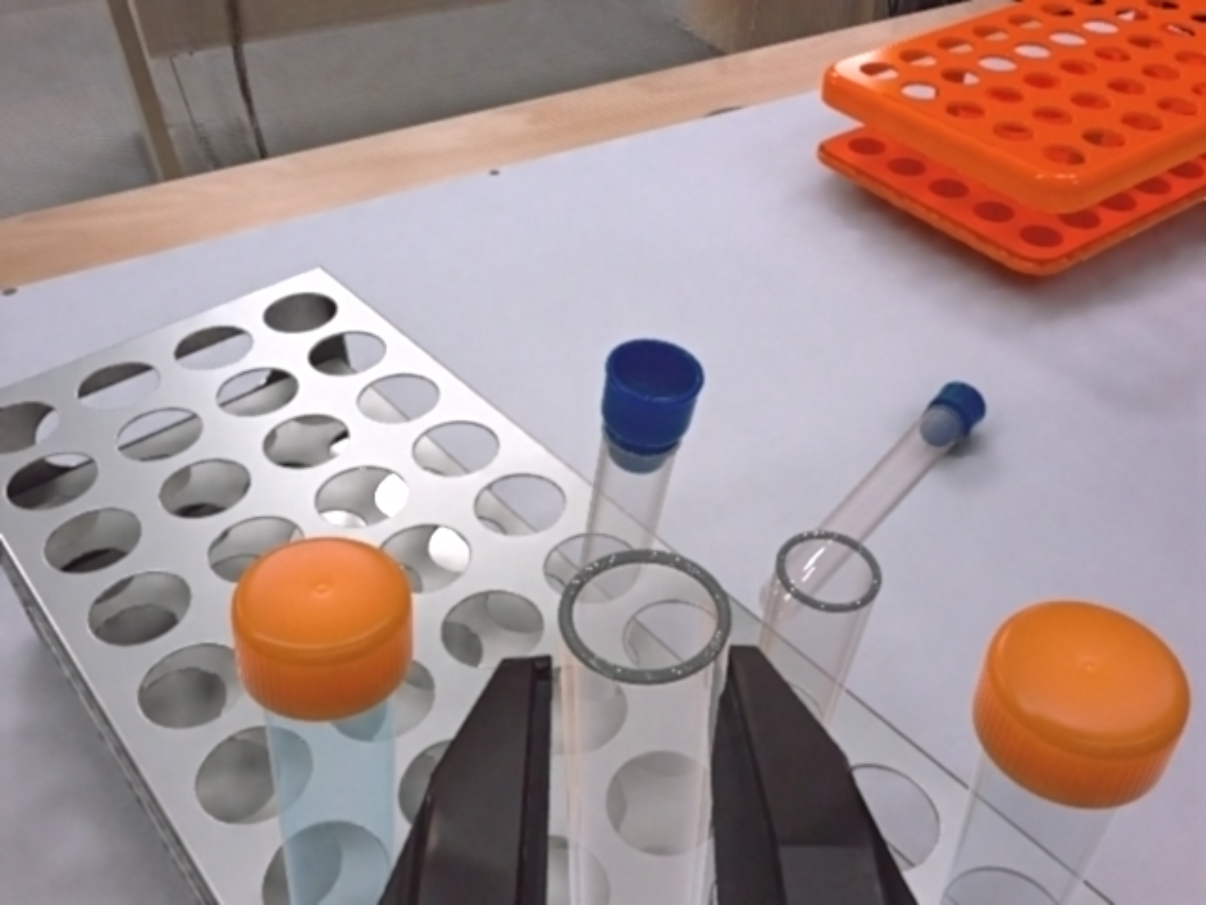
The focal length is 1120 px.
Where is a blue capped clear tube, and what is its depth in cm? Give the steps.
Location: (615, 523)
Edges: (591, 495), (663, 506)
Apparent size = sqrt((663 - 591)**2 + (506 - 495)**2) = 73 px
Real size ~ 1.3 cm
Depth = focal length * real size / apparent size = 1120 * 1.3 / 73 = 19.9 cm
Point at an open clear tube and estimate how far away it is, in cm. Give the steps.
Location: (645, 738)
Edges: (563, 726), (714, 726)
Apparent size = 714 - 563 = 151 px
Real size ~ 1.4 cm
Depth = focal length * real size / apparent size = 1120 * 1.4 / 151 = 10.4 cm
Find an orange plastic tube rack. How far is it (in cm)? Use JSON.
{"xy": [1029, 198], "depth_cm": 38.7}
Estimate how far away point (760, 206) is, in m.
0.469
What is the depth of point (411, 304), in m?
0.416
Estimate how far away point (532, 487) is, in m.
0.342
